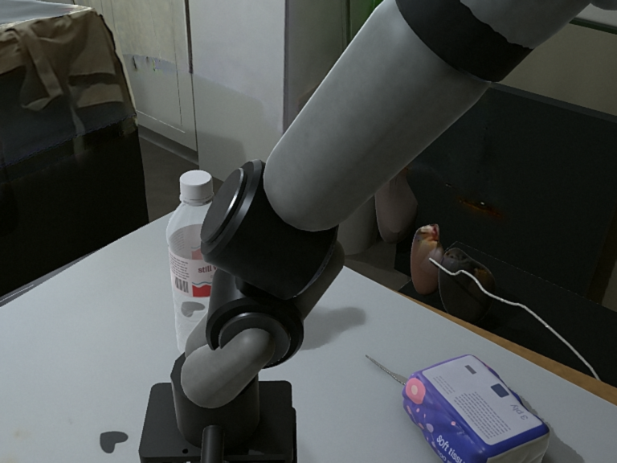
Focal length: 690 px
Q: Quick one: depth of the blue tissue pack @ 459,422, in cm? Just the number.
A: 63.2
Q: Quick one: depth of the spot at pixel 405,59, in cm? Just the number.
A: 28.7
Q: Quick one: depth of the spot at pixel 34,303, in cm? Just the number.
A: 83.0
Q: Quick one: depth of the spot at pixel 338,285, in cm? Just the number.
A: 88.1
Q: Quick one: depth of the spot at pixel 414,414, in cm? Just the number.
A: 67.7
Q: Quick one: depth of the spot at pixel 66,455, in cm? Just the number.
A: 65.4
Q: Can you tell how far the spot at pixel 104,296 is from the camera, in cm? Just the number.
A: 84.7
